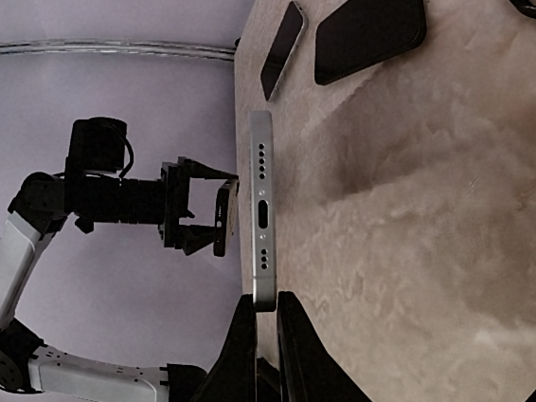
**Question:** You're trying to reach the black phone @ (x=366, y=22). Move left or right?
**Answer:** Right

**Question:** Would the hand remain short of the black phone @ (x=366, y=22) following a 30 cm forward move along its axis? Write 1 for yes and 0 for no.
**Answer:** 0

